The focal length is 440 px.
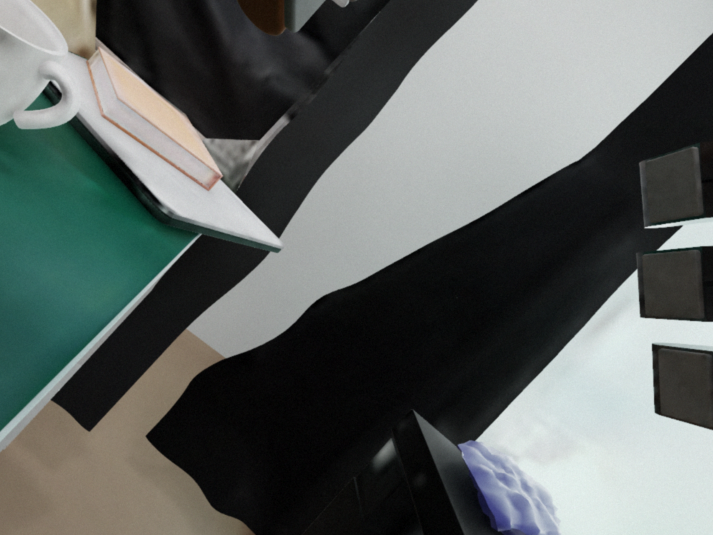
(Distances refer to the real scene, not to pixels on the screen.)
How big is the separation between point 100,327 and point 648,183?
0.290 meters

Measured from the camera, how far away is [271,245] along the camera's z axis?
0.682m

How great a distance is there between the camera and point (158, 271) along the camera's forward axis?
362 mm

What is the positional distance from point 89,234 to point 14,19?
163 mm

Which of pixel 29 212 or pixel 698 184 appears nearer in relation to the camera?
pixel 698 184

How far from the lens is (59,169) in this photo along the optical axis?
1.209 feet

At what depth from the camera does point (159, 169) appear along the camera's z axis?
1.719ft

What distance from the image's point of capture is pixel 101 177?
0.422 metres

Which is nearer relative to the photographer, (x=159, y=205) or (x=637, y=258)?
(x=637, y=258)

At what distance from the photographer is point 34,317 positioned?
22.2 centimetres

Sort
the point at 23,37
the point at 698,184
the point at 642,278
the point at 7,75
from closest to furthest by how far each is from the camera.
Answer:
1. the point at 698,184
2. the point at 642,278
3. the point at 7,75
4. the point at 23,37

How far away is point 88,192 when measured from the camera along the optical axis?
14.78 inches

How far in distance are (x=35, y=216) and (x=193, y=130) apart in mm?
483

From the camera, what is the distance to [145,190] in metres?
0.441

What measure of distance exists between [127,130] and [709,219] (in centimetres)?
57.1

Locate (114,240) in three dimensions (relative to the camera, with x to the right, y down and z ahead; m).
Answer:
(-0.192, -0.021, 0.345)

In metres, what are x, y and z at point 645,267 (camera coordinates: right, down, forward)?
(0.123, 0.000, 0.185)
